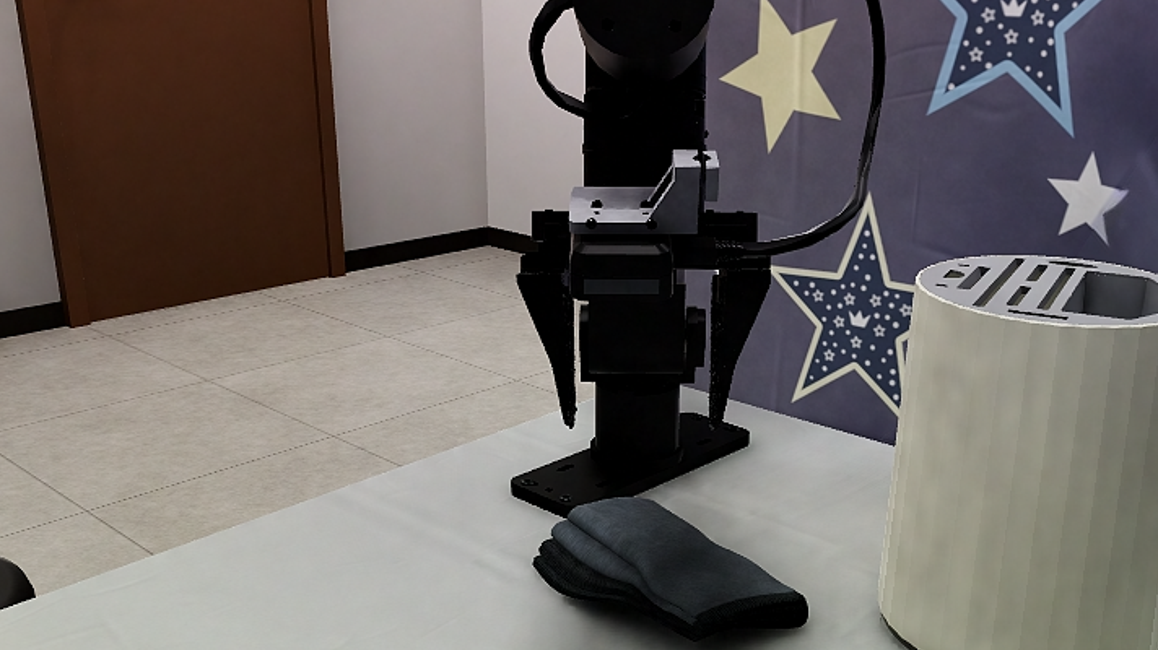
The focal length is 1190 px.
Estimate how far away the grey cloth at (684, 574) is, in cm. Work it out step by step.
Physical size ≈ 17.0 cm
Endpoints: (553, 527), (807, 619)
Size in the image = √((807 − 553)² + (619 − 527)²) = 270 px
Distance from the camera = focal length × physical size / size in the image = 1190 × 17.0 / 270 = 74.9 cm
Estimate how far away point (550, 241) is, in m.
0.55
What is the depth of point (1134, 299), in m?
0.65
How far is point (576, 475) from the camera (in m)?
0.85
